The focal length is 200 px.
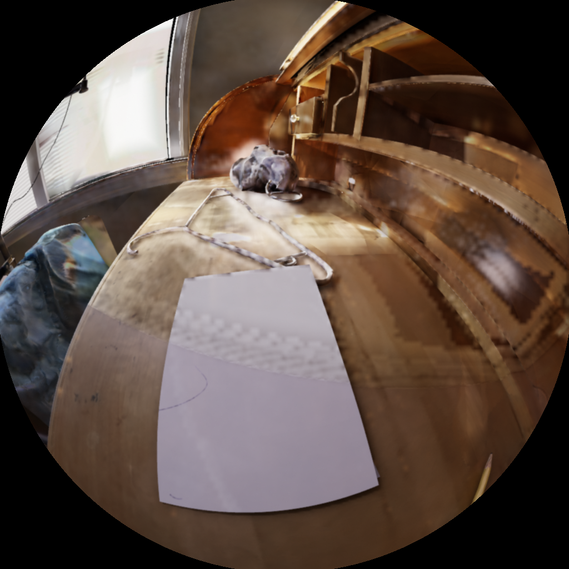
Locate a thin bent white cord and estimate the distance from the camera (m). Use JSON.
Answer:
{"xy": [329, 279], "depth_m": 0.209}

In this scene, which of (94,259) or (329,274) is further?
(94,259)

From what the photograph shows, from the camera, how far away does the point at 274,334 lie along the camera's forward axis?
0.512 ft

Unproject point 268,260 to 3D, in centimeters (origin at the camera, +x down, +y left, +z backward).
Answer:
(-2.8, 1.9, -22.7)

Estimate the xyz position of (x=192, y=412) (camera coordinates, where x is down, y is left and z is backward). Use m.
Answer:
(0.085, 0.061, -0.104)

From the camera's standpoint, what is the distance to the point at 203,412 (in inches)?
4.14

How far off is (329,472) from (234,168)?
554 millimetres

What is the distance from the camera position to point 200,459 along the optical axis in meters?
0.080

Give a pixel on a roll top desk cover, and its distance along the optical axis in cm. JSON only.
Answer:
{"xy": [288, 73], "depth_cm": 31.2}

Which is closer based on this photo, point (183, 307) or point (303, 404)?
point (303, 404)

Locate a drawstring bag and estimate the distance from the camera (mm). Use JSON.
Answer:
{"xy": [247, 174], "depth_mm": 432}

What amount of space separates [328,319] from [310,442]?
102 mm

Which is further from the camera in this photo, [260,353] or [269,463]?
[260,353]

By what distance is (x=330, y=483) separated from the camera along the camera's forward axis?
0.073m

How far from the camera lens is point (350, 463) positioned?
82 mm

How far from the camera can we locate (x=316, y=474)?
0.256ft

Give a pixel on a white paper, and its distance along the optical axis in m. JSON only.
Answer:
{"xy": [250, 389], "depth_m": 0.121}

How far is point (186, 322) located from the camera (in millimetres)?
159

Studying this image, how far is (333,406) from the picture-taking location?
113 mm

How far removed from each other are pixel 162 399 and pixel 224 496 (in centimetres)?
7.9

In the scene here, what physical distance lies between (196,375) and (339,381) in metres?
0.103
